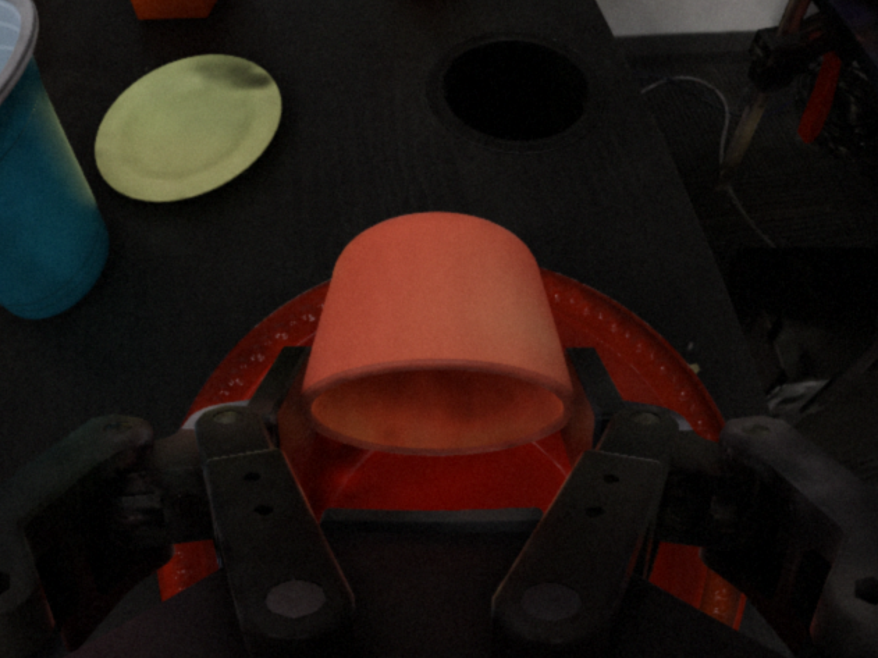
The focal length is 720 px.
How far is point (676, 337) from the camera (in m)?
0.279
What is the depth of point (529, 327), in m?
0.138
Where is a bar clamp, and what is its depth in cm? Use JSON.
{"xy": [775, 68], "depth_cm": 43.1}
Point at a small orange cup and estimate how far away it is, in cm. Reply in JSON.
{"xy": [400, 309], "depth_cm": 13.3}
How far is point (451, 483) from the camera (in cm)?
25.0
